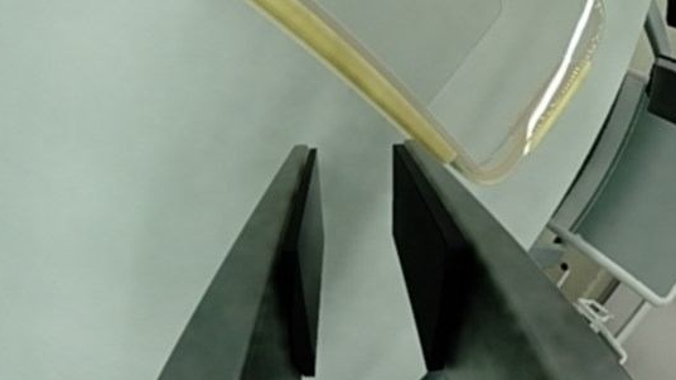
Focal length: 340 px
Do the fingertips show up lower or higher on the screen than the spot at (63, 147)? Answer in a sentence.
In the photo, the fingertips appear lower than the spot at (63, 147).
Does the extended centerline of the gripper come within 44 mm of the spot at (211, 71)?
No.
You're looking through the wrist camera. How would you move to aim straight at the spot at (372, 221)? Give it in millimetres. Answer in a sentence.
Adjust 20 mm right and 81 mm down.
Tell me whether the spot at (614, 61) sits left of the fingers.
No.
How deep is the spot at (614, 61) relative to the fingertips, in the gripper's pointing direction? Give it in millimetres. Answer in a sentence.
The spot at (614, 61) is 215 mm ahead.
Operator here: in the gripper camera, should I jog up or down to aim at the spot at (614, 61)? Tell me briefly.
In the picture, up.
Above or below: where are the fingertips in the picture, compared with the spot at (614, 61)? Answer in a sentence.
The fingertips appear below the spot at (614, 61) in the picture.
